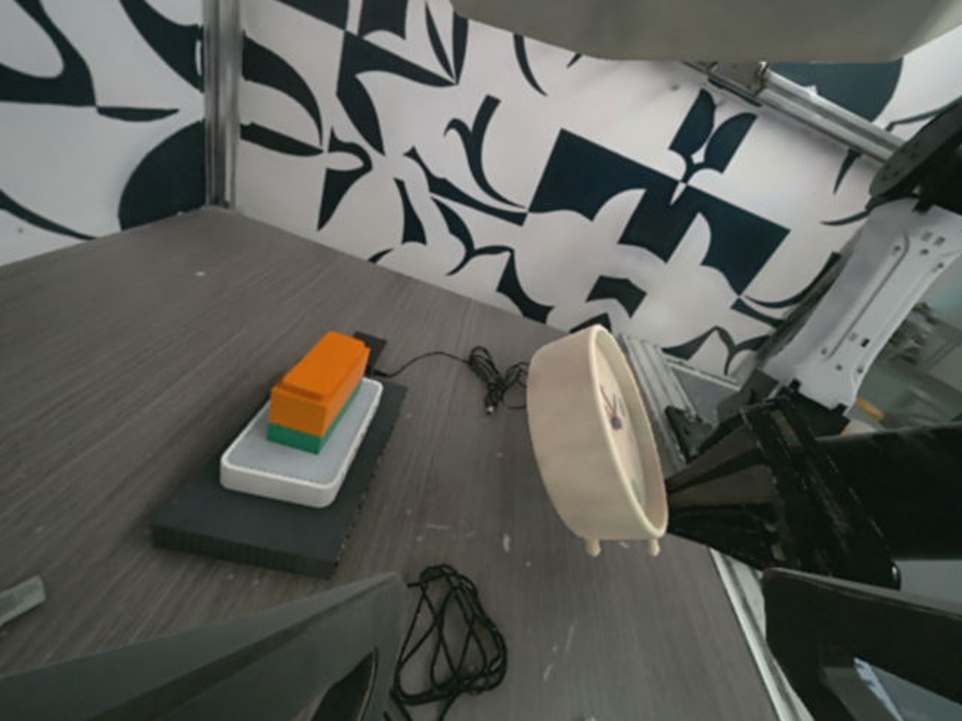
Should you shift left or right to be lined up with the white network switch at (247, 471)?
Pretty sure it's left.
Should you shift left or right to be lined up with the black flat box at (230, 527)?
Pretty sure it's left.
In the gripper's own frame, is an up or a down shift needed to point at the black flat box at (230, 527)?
In the gripper's frame, the vertical direction toward the black flat box at (230, 527) is down.
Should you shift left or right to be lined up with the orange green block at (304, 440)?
Pretty sure it's left.
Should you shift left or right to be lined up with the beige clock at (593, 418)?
Pretty sure it's right.
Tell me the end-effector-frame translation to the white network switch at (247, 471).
Shift 17.8 cm to the left, 1.5 cm down and 14.6 cm forward.
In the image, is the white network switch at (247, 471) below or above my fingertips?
In the image, the white network switch at (247, 471) is above the fingertips.
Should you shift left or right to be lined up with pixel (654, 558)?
Pretty sure it's right.
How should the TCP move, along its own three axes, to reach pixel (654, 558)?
In the tool frame, the offset from the fingertips to pixel (654, 558) is 10.8 cm to the right, 12.8 cm down and 27.3 cm forward.
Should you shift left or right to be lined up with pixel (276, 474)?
Pretty sure it's left.
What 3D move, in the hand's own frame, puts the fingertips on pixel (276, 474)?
The fingertips will meet pixel (276, 474) after a gripper-frame move of 16.4 cm to the left, 1.8 cm down and 15.2 cm forward.
